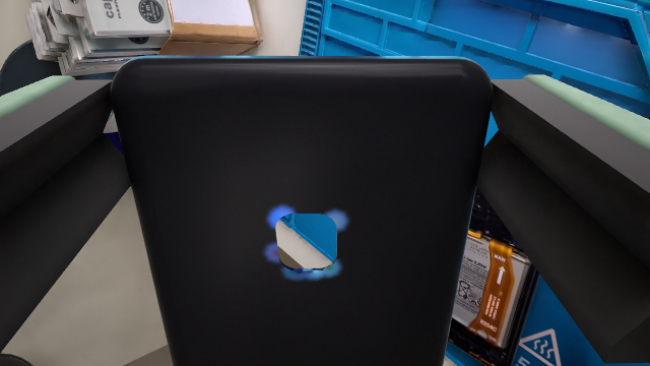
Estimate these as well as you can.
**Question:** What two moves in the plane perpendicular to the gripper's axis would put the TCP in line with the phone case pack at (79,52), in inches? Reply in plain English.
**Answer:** To center the phone case pack at (79,52) on the tool axis, the gripper moves 8.6 inches left and 2.0 inches down.

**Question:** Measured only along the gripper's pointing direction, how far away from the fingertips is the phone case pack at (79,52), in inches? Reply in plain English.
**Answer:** The approach-axis offset between the TCP and the phone case pack at (79,52) is 13.1 inches.

